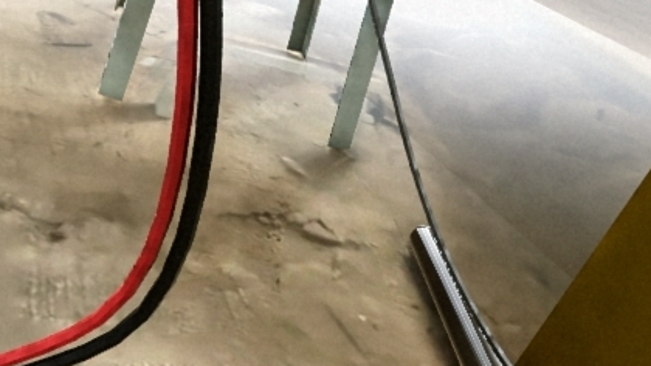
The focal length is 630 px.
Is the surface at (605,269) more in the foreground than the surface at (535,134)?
Yes.
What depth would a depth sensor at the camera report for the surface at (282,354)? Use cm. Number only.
53.1
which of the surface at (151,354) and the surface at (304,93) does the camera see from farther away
surface at (304,93)
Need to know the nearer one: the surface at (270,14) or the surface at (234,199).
surface at (234,199)
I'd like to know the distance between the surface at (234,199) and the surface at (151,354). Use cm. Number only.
26.0
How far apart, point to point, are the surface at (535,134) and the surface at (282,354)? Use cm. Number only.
89.9
